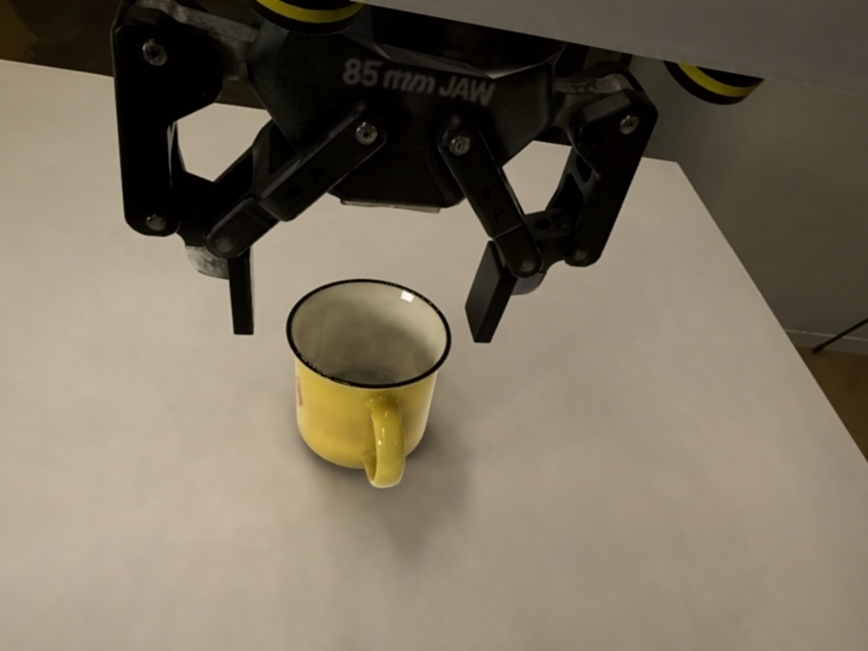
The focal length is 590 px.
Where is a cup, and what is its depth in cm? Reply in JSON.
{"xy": [352, 389], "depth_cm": 32.3}
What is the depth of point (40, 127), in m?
0.602
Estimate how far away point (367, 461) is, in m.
0.363
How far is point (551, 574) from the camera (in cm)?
35.6
